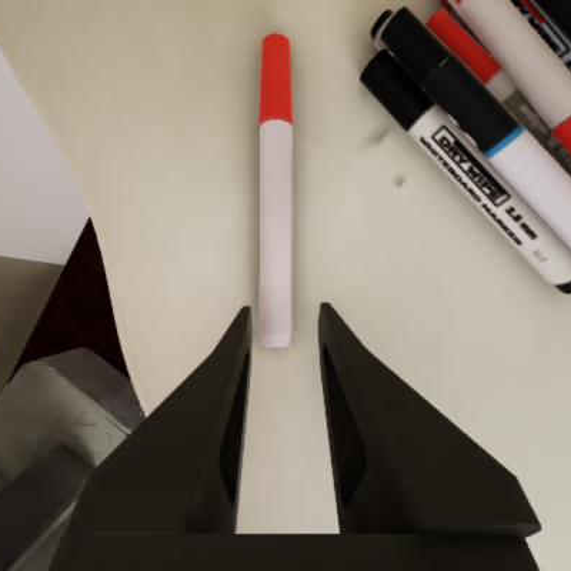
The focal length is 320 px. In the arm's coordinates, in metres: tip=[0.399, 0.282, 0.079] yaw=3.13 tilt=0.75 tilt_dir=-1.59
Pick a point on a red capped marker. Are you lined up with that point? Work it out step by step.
Red capped marker: pixel (270, 286)
Spot straight below the gripper: (283, 313)
Offset right in the image ~ -0.005 m
Offset up in the image ~ 0.012 m
Image right, in the arm's axes = (cos(yaw), sin(yaw)) = (cos(3.13), sin(3.13)) = (-1.000, 0.012)
Image up, in the arm's axes = (-sin(yaw), cos(yaw)) = (-0.012, -1.000)
Move = offset right * image right + offset up * image up = -0.005 * (-1.000, 0.012) + 0.012 * (-0.012, -1.000) = (0.005, -0.012) m
New position = tip + move = (0.399, 0.282) + (0.005, -0.012) = (0.404, 0.270) m
Length of the move = sqrt(0.005**2 + (-0.012)**2) = 0.013 m
Lined up (within 0.02 m)? 0.013 < 0.02, so yes
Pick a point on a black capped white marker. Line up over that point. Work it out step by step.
Black capped white marker: pixel (516, 213)
Spot straight below the gripper: (283, 313)
Offset right in the image ~ 0.103 m
Offset up in the image ~ 0.043 m
Image right, in the arm's axes = (cos(yaw), sin(yaw)) = (cos(3.13), sin(3.13)) = (-1.000, 0.012)
Image up, in the arm's axes = (-sin(yaw), cos(yaw)) = (-0.012, -1.000)
Move = offset right * image right + offset up * image up = 0.103 * (-1.000, 0.012) + 0.043 * (-0.012, -1.000) = (-0.104, -0.042) m
New position = tip + move = (0.399, 0.282) + (-0.104, -0.042) = (0.295, 0.240) m
Length of the move = sqrt((-0.104)**2 + (-0.042)**2) = 0.112 m
Lined up before moving (within 0.02 m)? 0.112 >= 0.02, so no
